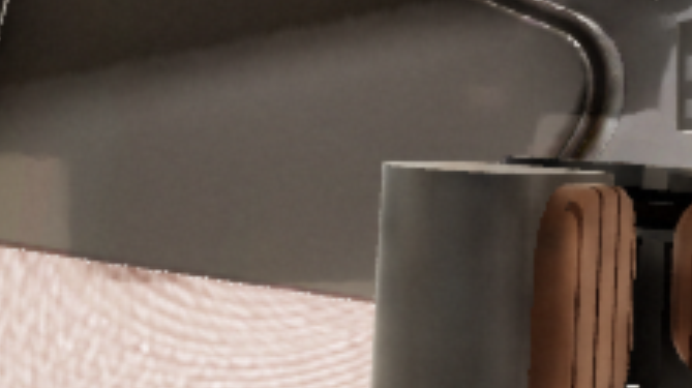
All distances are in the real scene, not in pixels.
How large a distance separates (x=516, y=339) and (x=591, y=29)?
5.96 inches

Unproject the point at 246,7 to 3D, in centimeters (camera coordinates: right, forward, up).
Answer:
(-2.3, 15.2, 4.4)

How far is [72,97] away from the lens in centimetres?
15.7

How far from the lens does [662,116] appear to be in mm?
188

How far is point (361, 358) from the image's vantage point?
242 mm

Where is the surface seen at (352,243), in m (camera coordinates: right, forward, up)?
(0.003, 0.203, -0.014)

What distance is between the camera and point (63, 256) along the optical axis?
182mm

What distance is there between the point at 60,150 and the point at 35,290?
0.049 meters

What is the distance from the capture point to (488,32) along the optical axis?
0.559 feet

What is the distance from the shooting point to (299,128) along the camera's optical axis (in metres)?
0.175

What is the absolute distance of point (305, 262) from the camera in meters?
0.203

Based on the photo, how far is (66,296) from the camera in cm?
19.6

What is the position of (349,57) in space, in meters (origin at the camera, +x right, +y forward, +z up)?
(0.001, 0.166, 0.035)

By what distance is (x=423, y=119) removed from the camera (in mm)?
182
